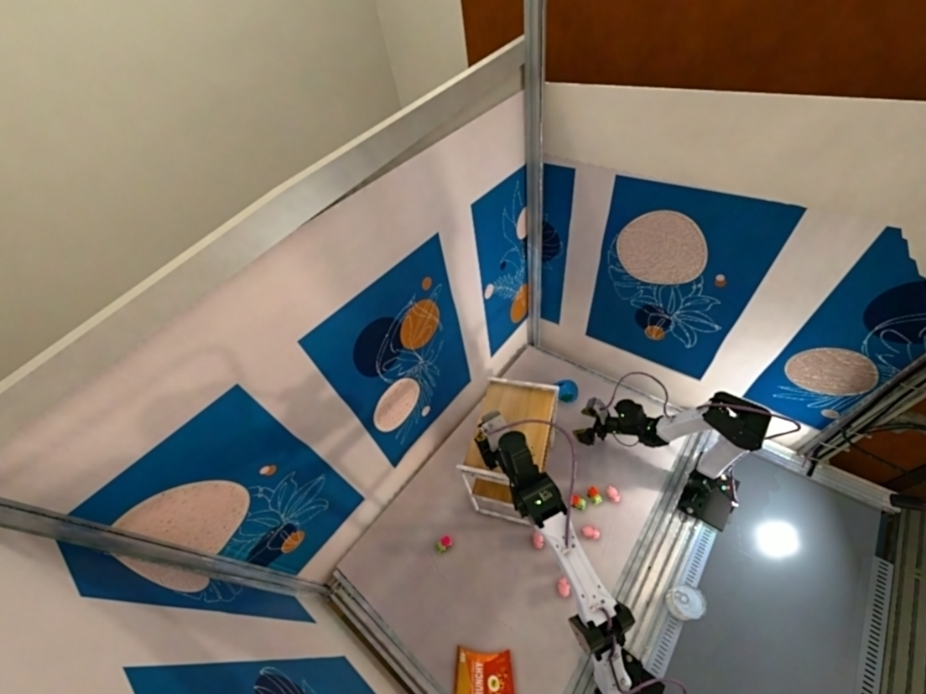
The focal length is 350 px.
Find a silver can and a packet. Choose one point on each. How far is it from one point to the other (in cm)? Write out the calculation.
Silver can: pixel (687, 598), depth: about 89.4 cm
Packet: pixel (476, 680), depth: about 88.3 cm
Offset in the image plane: about 57.5 cm
Depth offset = 89.4 - 88.3 = 1.1 cm
Distance = sqrt(offset in the image plane^2 + depth offset^2) = sqrt(57.5^2 + 1.1^2) = 57.5 cm
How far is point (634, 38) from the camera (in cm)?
79.7
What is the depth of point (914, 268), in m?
0.706
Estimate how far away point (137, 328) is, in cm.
47.4
